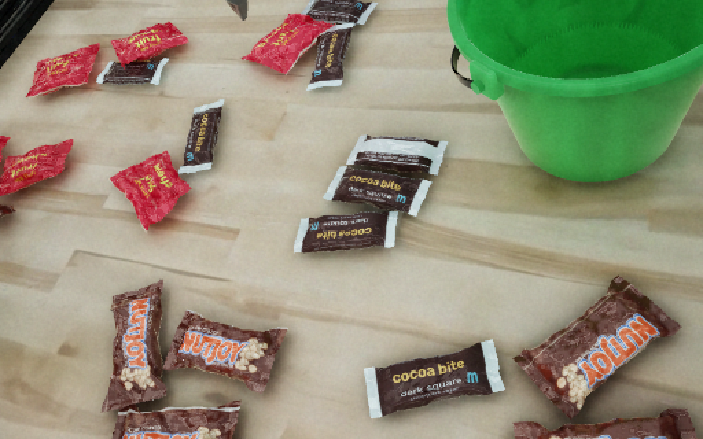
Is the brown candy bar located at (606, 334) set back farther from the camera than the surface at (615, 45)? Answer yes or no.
No.
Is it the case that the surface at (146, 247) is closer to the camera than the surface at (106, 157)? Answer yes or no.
Yes.
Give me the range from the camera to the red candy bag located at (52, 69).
Around 70.2 centimeters.
